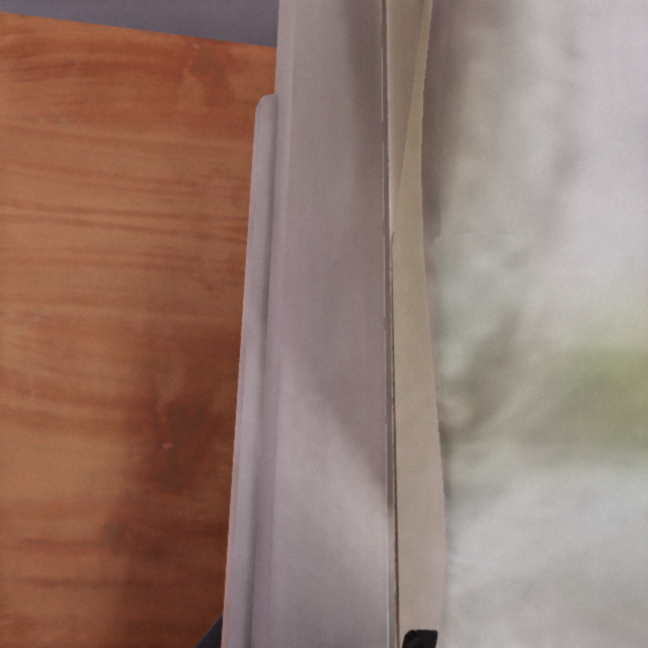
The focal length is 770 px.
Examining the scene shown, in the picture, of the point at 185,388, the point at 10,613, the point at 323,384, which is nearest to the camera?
the point at 323,384

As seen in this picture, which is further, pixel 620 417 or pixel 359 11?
pixel 359 11

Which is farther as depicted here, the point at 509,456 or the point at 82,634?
the point at 82,634

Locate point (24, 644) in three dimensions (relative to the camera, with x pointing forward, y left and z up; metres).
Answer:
(0.189, 0.074, -0.079)

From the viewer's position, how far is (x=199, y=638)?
0.647 ft

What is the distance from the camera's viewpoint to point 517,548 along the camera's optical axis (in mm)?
78

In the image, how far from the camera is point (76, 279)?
0.737ft

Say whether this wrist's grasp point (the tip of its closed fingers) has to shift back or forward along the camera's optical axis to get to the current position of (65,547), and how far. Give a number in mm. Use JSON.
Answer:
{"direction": "forward", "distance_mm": 94}

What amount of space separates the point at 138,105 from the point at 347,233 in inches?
6.84

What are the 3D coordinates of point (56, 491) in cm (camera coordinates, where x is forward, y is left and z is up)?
(20.3, 7.1, -4.5)

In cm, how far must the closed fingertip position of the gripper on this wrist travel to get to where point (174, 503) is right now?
11.1

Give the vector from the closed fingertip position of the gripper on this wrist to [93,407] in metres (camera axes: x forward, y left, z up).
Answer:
(0.107, 0.066, 0.017)

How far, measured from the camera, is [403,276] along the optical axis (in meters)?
0.177

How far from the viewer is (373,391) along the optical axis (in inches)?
3.60

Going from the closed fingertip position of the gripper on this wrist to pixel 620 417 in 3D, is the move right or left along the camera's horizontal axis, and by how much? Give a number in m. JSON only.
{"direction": "right", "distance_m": 0.023}

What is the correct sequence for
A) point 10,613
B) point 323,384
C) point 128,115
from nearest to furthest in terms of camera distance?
point 323,384 < point 10,613 < point 128,115

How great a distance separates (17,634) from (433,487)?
0.419 feet

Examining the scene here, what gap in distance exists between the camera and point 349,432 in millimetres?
89

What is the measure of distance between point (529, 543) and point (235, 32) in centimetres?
25.0

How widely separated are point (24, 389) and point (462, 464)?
0.173m

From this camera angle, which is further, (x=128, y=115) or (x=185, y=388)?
(x=128, y=115)

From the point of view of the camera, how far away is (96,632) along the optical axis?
0.634ft

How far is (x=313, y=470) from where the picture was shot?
0.283ft

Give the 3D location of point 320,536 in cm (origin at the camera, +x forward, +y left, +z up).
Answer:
(8.4, 0.0, -2.3)

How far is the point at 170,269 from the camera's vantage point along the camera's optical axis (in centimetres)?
23.1

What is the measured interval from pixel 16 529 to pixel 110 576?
2.7 centimetres

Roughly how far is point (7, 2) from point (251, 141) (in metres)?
0.104
